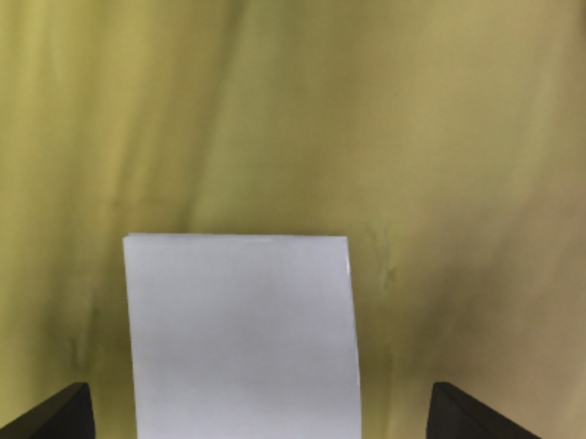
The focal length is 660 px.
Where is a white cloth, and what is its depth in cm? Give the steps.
Pixel: (249, 309)
Endpoints: (135, 400), (359, 384)
Size in the image = √((359 - 135)² + (400 - 384)²) = 225 px
Actual size ≈ 5.3 cm
Depth = focal length · actual size / size in the image = 660 · 5.3 / 225 = 15.5 cm
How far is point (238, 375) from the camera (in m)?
0.15
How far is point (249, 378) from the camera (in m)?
0.15
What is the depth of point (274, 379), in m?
0.15
